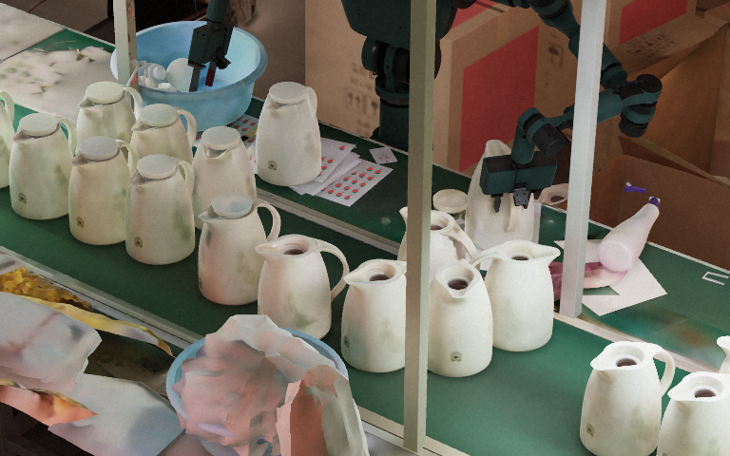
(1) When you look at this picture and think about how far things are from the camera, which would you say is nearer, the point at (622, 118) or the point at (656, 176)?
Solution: The point at (622, 118)
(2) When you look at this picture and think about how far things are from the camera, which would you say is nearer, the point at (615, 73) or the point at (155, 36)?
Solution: The point at (615, 73)
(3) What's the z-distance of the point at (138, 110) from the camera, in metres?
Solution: Roughly 4.74 metres
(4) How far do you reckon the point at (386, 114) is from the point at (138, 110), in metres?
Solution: Roughly 0.58 metres
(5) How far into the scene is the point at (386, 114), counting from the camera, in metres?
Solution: Roughly 4.84 metres
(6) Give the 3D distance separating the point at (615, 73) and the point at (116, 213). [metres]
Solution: Roughly 1.11 metres
